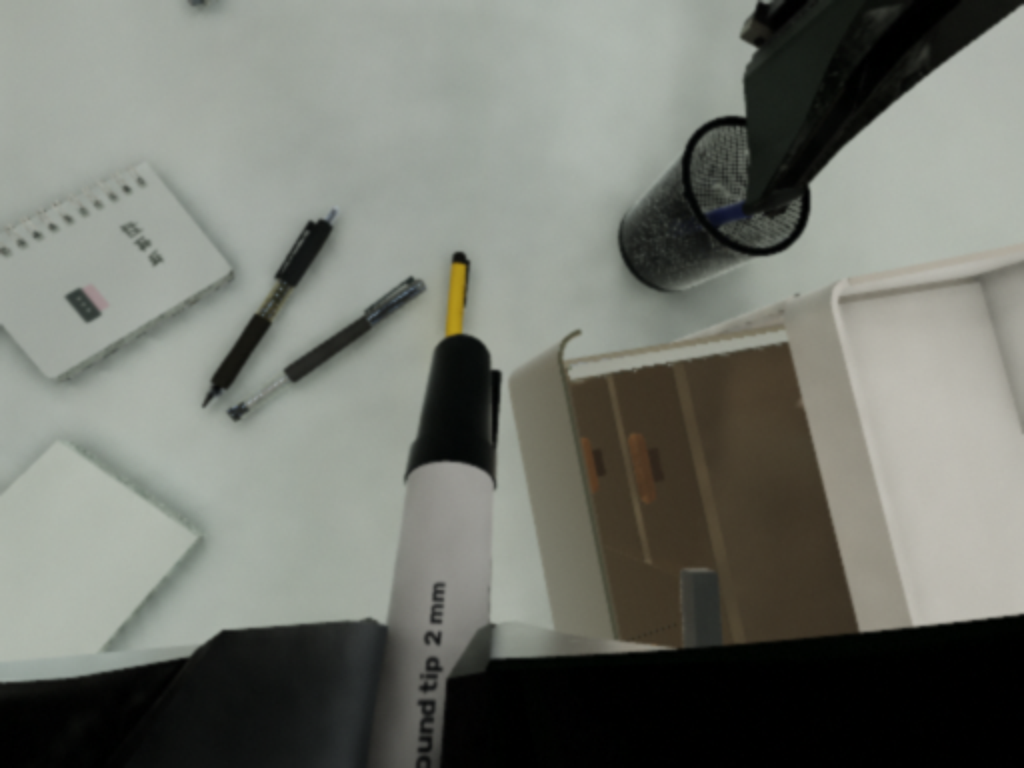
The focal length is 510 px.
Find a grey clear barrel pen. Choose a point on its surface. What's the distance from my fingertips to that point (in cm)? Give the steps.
Where the fingertips would meet: pixel (439, 615), depth ≈ 7.9 cm
Grey clear barrel pen: pixel (309, 363), depth ≈ 31.6 cm
Ahead = object depth − fingertip depth = 31.6 − 7.9 = 23.7 cm
Right of the fingertips ≈ -11.4 cm
Down from the fingertips ≈ -4.9 cm
Straight-line distance = √(ahead² + right² + down²) = √(23.7² + (-11.4)² + (-4.9)²) = 26.8 cm
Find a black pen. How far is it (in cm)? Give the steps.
Pixel: (241, 353)
Edges: (207, 407), (332, 206)
Size in pixels = √((332 − 207)² + (407 − 206)²) = 237 px
Actual size ≈ 14.8 cm
Distance from the camera = focal length × actual size / size in pixels = 510 × 14.8 / 237 = 31.8 cm
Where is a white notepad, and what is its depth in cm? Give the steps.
Pixel: (55, 265)
Edges: (59, 202), (140, 335)
Size in pixels = √((140 − 59)² + (335 − 202)²) = 156 px
Actual size ≈ 8.5 cm
Distance from the camera = focal length × actual size / size in pixels = 510 × 8.5 / 156 = 27.8 cm
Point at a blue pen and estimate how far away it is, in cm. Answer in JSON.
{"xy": [747, 211], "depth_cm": 29.7}
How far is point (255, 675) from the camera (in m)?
0.04
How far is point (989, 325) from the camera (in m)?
0.19
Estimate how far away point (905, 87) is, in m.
0.24
